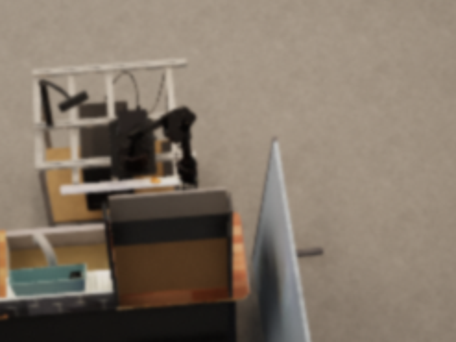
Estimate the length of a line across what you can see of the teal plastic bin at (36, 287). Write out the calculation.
Actual size ≈ 23.2 cm
Edges: (7, 283), (86, 277)
Apparent size = √((86 − 7)² + (283 − 277)²) = 79 px
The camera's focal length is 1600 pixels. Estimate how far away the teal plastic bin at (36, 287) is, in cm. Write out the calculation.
Distance from the camera = focal length × actual size ÷ apparent size = 1600 × 23.2 ÷ 79 = 469.9 cm
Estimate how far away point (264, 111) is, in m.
5.63
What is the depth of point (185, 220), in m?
4.28
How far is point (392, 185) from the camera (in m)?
5.47
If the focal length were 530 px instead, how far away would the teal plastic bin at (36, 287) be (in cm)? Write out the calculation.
Distance from the camera = focal length × actual size ÷ apparent size = 530 × 23.2 ÷ 79 = 155.6 cm
